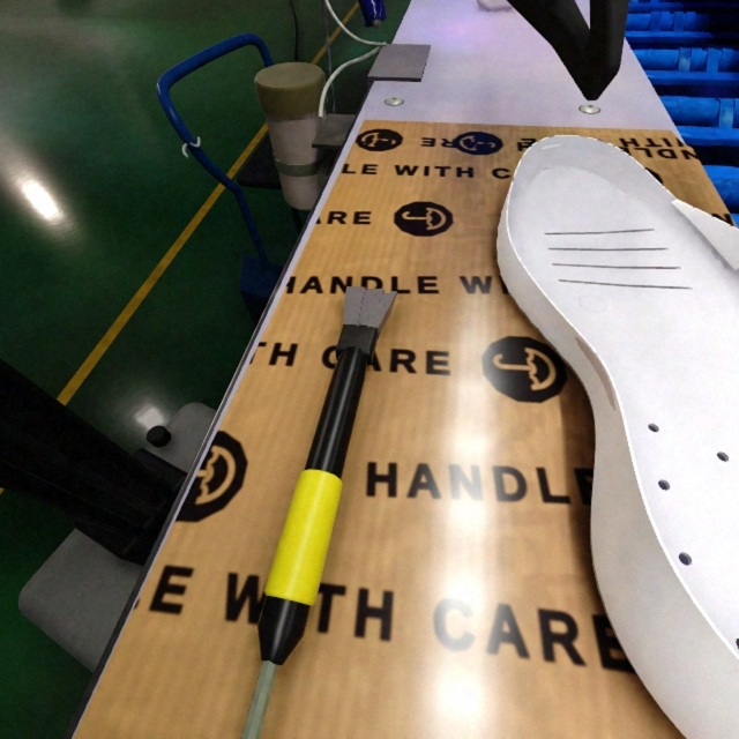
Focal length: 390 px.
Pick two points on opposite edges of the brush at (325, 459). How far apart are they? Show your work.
Physical size ≈ 13.4 cm
Edge pixels: (272, 662), (370, 289)
Size in pixels = √((370 − 272)² + (662 − 289)²) = 386 px
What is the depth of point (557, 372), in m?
0.158
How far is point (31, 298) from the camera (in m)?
1.397
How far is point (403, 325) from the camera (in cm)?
17.5
